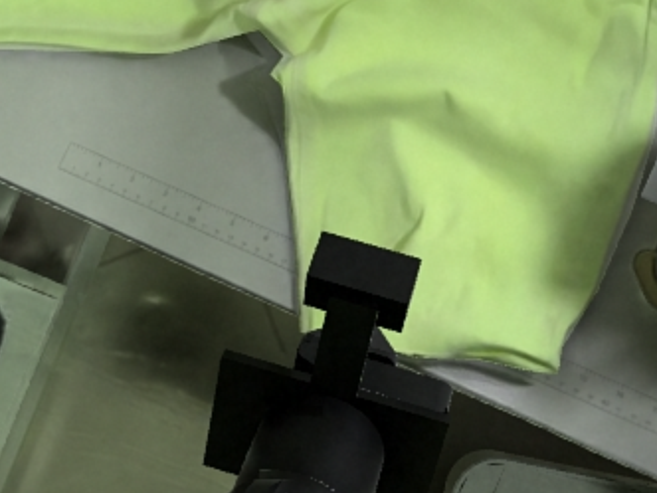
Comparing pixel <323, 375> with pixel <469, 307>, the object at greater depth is pixel <469, 307>.
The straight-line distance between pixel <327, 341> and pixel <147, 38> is 405 mm.
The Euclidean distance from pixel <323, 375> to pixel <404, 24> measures 378 mm.
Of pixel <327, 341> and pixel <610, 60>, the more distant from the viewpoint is pixel <610, 60>.
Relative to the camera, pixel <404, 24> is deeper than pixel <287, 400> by 289 mm.
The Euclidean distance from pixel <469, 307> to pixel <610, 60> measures 195 mm.
